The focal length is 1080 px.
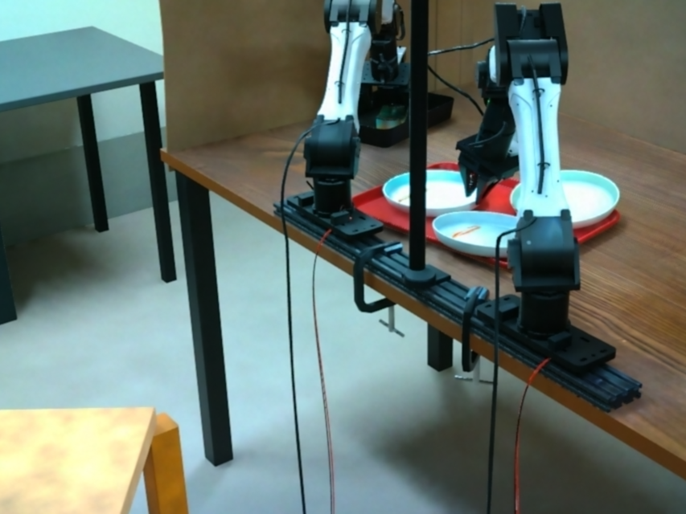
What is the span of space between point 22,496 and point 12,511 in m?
0.023

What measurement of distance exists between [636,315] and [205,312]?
1.062 meters

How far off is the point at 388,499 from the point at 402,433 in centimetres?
25.2

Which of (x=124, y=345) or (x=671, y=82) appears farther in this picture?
(x=124, y=345)

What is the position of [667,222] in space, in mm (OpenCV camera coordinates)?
(549, -59, 1824)

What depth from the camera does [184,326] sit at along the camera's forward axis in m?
3.098

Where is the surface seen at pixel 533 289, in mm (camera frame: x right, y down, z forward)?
(242, 41, 1371)

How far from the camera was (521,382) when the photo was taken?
2.763m

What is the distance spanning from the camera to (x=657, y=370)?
4.572ft

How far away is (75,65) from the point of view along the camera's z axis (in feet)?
10.173

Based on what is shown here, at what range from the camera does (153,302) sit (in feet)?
10.634

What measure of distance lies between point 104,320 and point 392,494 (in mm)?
1168

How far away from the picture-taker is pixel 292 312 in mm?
3156

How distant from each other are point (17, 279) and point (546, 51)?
2.384 m

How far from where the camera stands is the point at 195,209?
2217mm

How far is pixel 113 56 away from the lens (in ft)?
10.432

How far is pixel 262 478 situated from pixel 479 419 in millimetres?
552

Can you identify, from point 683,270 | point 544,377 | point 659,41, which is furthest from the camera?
point 659,41

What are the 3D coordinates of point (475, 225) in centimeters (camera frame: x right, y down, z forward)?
(22.3, -5.3, 181.4)

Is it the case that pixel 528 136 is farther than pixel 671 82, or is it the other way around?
pixel 671 82

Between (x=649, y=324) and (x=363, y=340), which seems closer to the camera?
(x=649, y=324)

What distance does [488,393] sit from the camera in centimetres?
272.1

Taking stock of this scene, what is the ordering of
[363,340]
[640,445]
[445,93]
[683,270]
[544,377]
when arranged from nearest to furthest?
[640,445] < [544,377] < [683,270] < [445,93] < [363,340]
